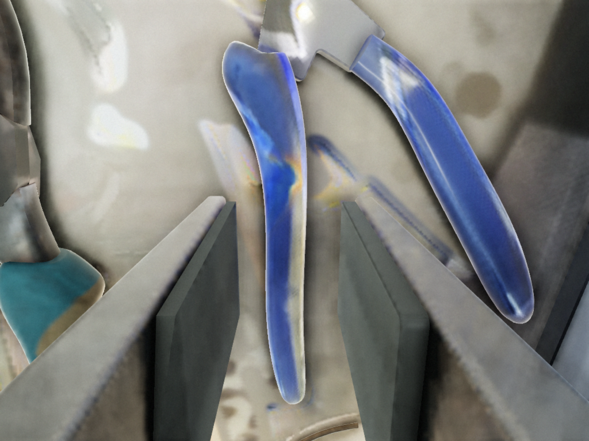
Q1. So how far away from us is the thin brown offcut at (326, 430) in this picture?
A1. 131 mm

Q2. From where the camera stands, is the surface at (287, 151) or the surface at (431, 238) closer?
A2. the surface at (287, 151)

Q3. How far is the blue-handled cutters at (275, 116) from me, looking through this camera?
A3. 92 mm

Q4. Estimate how far from the lens the surface at (358, 306) is.
A4. 69 mm

Q5. In three-dimensional space, how far apart are the blue-handled cutters at (275, 116) and the surface at (431, 238)?
A5. 59 mm

